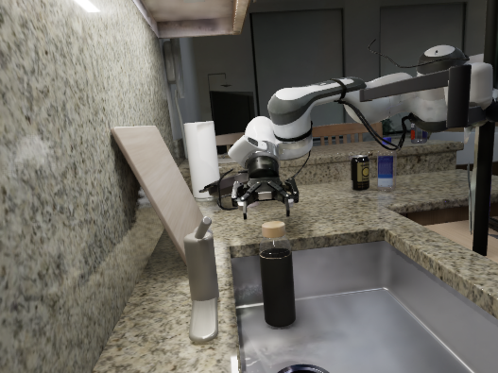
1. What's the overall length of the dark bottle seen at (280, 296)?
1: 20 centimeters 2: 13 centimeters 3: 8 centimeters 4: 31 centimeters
1
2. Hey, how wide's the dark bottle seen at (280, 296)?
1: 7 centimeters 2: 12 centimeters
1
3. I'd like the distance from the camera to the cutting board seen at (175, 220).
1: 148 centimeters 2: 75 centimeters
2
